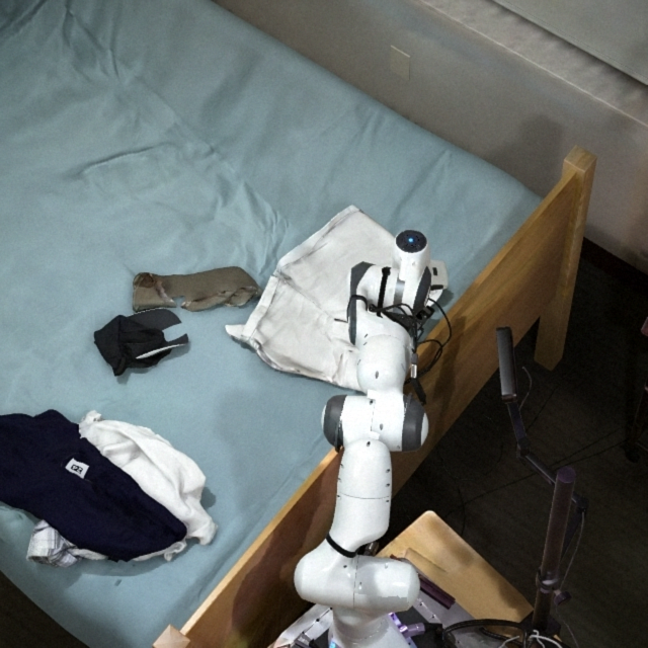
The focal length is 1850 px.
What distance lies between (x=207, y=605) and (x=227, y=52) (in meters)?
1.640

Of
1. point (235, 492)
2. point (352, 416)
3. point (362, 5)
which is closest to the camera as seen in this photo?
point (352, 416)

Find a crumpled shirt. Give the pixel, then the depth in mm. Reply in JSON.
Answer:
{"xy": [53, 548], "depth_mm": 4140}

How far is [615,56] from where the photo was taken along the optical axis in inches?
190.11

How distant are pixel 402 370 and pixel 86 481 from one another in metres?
0.809

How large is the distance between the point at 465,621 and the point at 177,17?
74.78 inches

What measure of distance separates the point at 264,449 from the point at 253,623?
0.403m

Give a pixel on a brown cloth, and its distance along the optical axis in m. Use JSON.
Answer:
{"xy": [234, 294], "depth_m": 4.505}

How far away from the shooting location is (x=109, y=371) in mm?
4444

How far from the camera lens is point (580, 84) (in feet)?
15.940

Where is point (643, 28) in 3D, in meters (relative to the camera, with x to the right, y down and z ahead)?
(0.808, -0.747, 4.675)

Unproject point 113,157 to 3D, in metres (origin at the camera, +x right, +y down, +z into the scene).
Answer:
(-0.543, -0.430, 4.774)

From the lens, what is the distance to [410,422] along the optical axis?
12.299ft

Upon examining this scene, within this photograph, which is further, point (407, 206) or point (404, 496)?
point (404, 496)

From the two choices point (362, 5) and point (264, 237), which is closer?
point (264, 237)

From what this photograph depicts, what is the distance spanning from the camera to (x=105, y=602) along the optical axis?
13.717 feet

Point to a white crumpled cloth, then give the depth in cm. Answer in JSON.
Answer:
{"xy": [152, 454], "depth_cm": 416.2}

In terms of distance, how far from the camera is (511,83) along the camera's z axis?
5069mm

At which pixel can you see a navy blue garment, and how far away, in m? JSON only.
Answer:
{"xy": [76, 504], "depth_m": 4.136}

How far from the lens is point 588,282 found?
5.470 metres

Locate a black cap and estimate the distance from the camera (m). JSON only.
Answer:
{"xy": [118, 338], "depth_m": 4.412}

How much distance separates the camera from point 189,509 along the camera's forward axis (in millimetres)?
4157
